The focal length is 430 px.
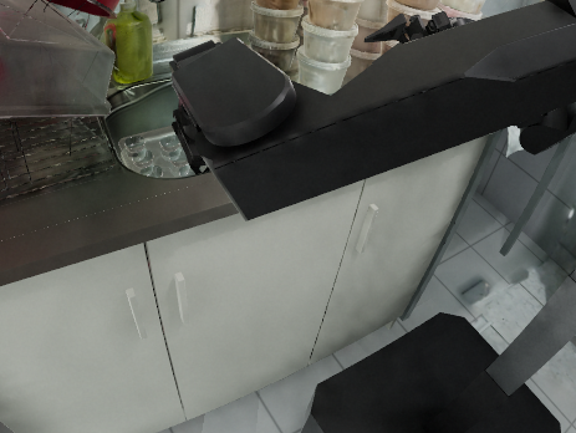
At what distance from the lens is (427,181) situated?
90.5 centimetres

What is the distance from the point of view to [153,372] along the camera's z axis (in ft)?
2.725

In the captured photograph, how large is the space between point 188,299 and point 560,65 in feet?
2.131

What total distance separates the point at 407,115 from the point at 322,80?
23.25 inches

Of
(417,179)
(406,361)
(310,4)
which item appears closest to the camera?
(310,4)

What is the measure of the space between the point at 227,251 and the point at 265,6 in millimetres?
522

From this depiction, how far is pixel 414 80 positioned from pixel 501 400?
0.737 metres

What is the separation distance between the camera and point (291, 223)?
2.416 feet

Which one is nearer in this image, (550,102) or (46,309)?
(550,102)

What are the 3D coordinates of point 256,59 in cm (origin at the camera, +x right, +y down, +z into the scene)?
(-2.7, -13.7, 35.3)

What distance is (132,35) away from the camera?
75.2cm

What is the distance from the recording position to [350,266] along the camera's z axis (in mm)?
968

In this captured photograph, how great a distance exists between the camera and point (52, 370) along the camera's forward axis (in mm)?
655

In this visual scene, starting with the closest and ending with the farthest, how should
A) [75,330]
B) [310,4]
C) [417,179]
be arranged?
[75,330], [310,4], [417,179]

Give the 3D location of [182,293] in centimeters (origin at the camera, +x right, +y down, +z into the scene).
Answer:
(-17.1, 12.5, 67.3)

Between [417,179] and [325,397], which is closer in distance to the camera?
[417,179]

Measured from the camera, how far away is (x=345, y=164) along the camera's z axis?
12.66 inches

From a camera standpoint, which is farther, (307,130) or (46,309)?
(46,309)

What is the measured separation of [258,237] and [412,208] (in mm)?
413

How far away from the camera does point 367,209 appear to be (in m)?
0.843

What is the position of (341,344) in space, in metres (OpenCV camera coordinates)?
(0.168, 0.403, 1.301)

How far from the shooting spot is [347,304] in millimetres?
1108

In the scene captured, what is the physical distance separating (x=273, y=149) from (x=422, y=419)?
1009 millimetres
